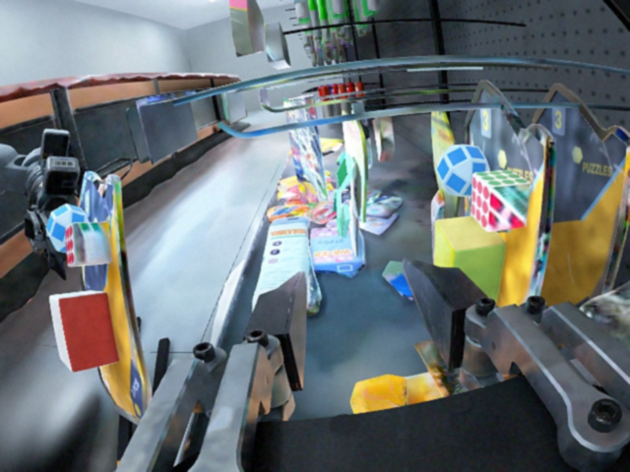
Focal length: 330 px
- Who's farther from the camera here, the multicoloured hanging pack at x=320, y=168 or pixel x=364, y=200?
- The multicoloured hanging pack at x=320, y=168.
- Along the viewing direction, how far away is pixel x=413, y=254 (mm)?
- 506 mm.
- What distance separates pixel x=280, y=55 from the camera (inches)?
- 13.5 in.
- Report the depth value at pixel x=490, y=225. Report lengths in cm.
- 18.5 cm.
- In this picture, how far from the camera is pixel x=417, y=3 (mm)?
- 744 mm.
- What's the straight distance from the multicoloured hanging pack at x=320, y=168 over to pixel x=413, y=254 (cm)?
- 23.9 cm.
